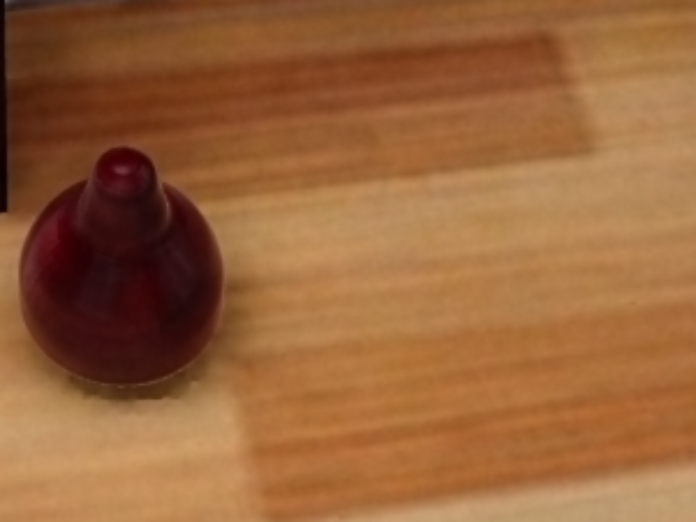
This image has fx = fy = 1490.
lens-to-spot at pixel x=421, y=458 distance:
0.228 metres
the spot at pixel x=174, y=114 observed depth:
0.256 metres
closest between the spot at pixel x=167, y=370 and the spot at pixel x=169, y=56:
the spot at pixel x=167, y=370
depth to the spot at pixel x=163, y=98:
0.258 metres
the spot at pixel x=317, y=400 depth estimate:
0.231 metres
